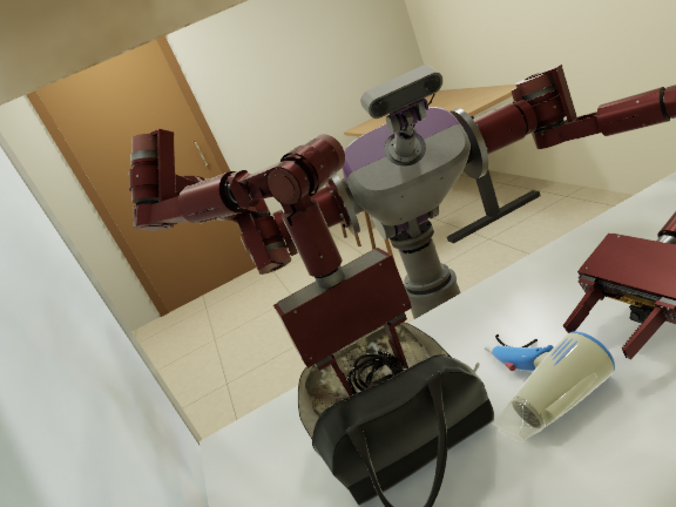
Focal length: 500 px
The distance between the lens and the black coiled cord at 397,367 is 692 mm.
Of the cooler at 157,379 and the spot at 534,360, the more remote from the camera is the cooler at 157,379.
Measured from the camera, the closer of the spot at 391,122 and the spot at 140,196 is the spot at 140,196.
